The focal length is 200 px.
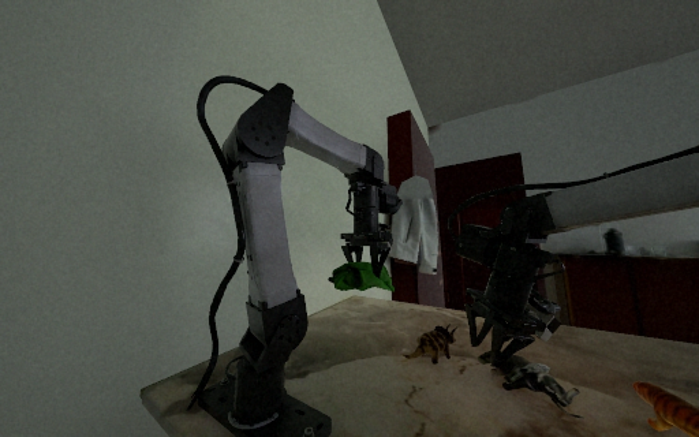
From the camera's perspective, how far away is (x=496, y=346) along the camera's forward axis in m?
0.326

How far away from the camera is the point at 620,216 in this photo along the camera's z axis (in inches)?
9.80

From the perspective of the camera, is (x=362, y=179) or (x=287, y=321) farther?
(x=362, y=179)

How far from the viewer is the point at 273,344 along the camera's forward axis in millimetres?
256

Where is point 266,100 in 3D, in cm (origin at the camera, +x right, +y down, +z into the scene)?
(-11.3, -16.2, 27.7)

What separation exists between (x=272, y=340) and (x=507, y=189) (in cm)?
41.2

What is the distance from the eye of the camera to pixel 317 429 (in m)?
0.242

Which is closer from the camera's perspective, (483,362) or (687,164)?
(687,164)

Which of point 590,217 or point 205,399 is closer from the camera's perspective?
point 590,217

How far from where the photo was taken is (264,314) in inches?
10.10

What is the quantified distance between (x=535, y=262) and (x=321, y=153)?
0.399 meters

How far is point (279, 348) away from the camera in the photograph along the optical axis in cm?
26.0

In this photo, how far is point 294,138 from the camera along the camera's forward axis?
1.100 ft

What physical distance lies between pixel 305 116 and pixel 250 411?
0.417 m

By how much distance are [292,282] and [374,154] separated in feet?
1.027

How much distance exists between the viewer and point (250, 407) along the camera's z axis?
0.808 ft

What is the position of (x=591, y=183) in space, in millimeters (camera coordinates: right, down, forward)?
(319, -46, 267)
